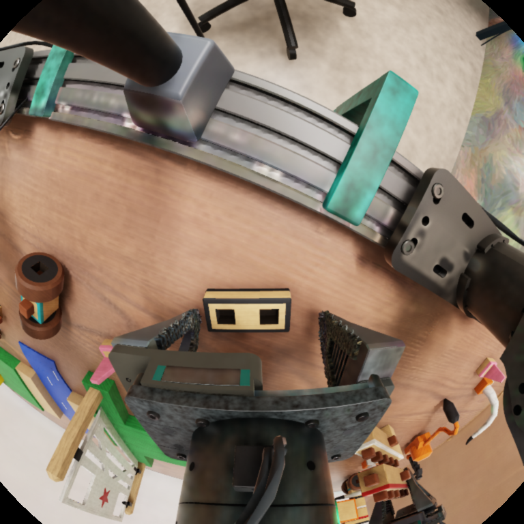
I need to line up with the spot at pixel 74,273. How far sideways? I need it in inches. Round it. left by 7 inches
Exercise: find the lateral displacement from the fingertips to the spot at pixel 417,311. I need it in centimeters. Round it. right by 15 centimeters
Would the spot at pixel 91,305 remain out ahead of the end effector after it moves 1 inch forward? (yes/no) no
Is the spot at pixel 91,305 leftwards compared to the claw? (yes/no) yes
